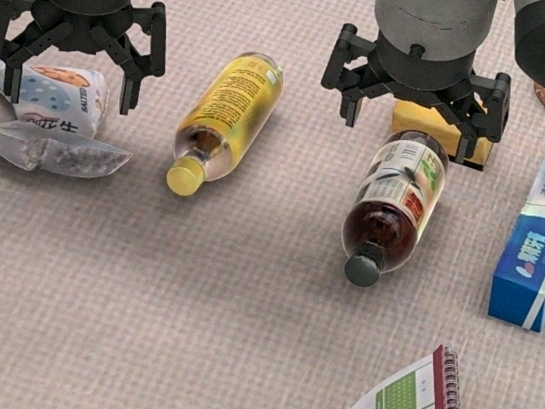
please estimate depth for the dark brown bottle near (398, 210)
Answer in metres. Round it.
Seen from the camera, the dark brown bottle near (398, 210) lies at a depth of 1.8 m.
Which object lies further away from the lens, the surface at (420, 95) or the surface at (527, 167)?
Of the two, the surface at (420, 95) and the surface at (527, 167), the farther is the surface at (527, 167).
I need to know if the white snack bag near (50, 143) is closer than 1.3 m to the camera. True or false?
false
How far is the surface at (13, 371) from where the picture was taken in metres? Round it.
The depth of the surface at (13, 371) is 1.6 m.
